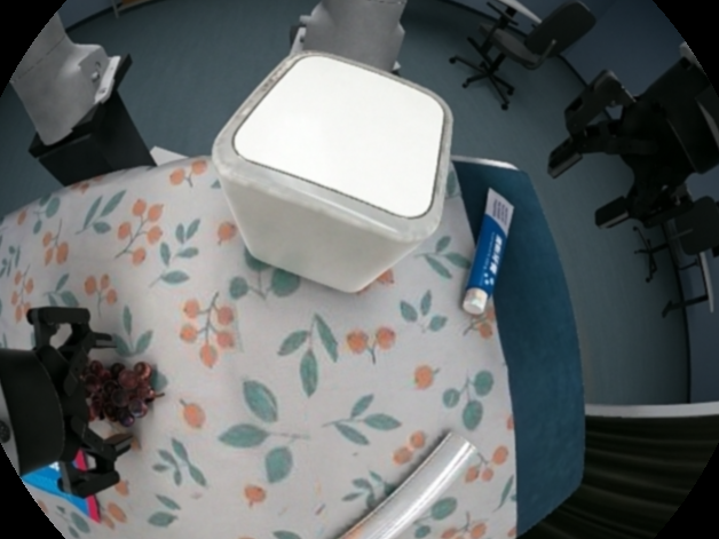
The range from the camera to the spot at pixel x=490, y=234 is 316mm.
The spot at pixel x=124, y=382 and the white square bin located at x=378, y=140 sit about 280mm from each other.
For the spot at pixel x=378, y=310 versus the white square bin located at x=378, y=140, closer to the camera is the white square bin located at x=378, y=140.
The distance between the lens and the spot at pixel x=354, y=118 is 153mm.
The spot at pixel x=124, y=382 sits 163mm from the camera.
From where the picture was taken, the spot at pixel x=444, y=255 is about 316mm away.
